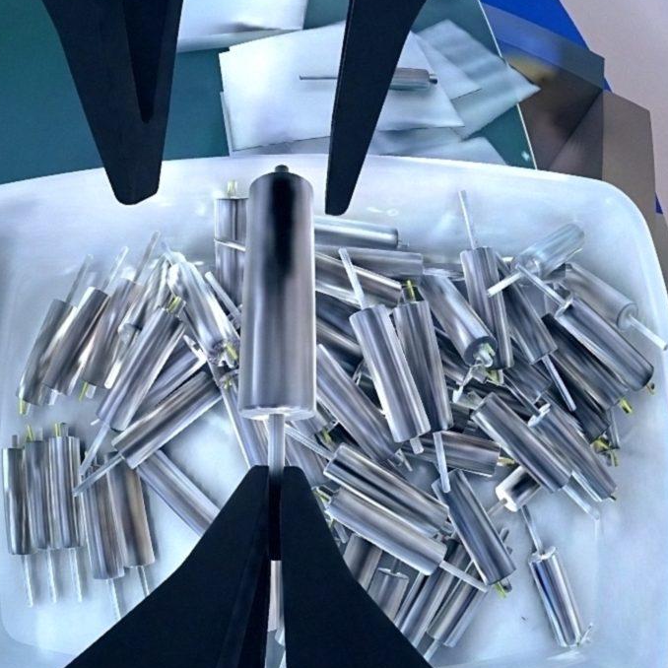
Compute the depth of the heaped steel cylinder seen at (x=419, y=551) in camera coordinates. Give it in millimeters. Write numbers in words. one hundred sixty-two millimetres
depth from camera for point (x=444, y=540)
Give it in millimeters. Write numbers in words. one hundred seventy-five millimetres
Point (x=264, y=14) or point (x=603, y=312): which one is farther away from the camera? point (x=264, y=14)
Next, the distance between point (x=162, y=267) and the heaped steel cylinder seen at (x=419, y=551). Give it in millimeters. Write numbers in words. one hundred sixty-three millimetres
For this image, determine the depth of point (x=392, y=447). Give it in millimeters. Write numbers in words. one hundred seventy millimetres
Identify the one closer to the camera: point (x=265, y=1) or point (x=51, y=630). point (x=51, y=630)
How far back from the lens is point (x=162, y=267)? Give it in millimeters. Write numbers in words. one hundred ninety-seven millimetres
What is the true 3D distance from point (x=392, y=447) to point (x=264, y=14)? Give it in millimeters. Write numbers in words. two hundred ninety-eight millimetres
